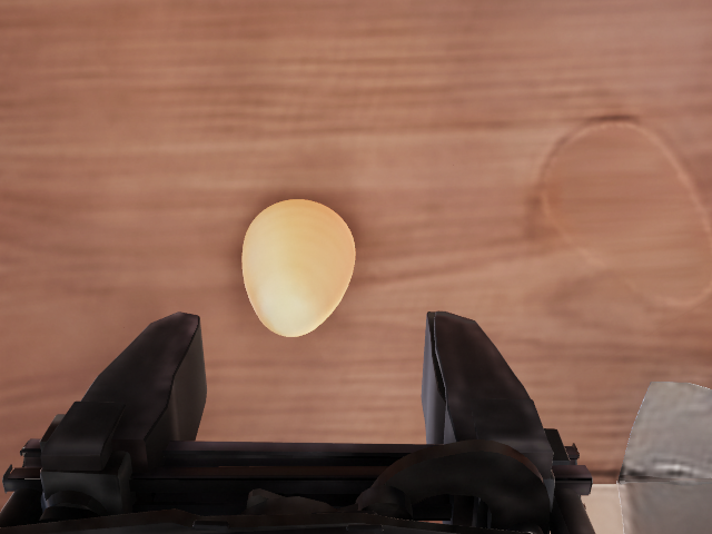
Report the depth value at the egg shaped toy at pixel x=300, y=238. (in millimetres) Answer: 191 mm.
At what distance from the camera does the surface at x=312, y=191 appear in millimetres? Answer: 211 mm.
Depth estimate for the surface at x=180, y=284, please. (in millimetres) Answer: 223 mm.
